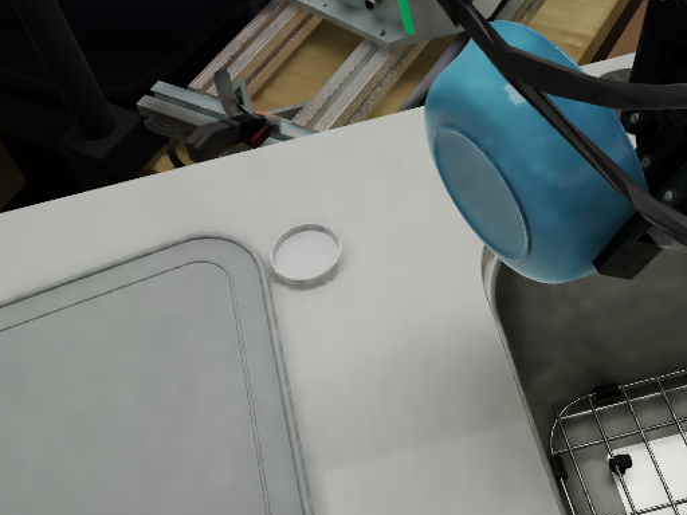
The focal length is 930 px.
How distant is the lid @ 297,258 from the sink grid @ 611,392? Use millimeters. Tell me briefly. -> Estimated: 292 millimeters.
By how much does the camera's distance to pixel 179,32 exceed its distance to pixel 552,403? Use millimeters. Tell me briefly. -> I'd say 310 millimeters.
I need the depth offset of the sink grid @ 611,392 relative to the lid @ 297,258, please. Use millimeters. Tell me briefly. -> 147 millimeters behind.
